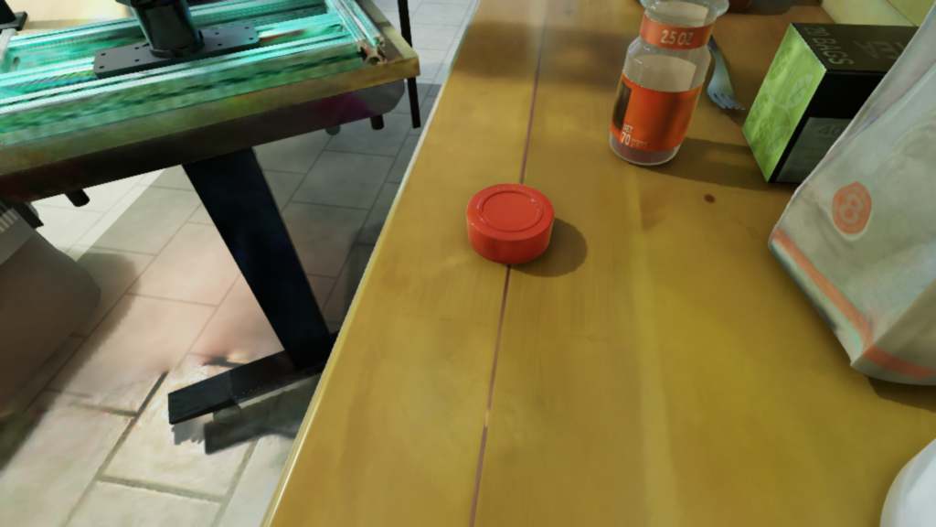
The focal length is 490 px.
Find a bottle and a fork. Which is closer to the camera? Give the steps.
Bottle: pixel (653, 132), depth ~ 32.8 cm
Fork: pixel (716, 84), depth ~ 42.4 cm
Comparison: 32.8 < 42.4
Answer: bottle
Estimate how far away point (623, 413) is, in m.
0.226
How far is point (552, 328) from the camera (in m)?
0.259
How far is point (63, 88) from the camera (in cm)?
58.4
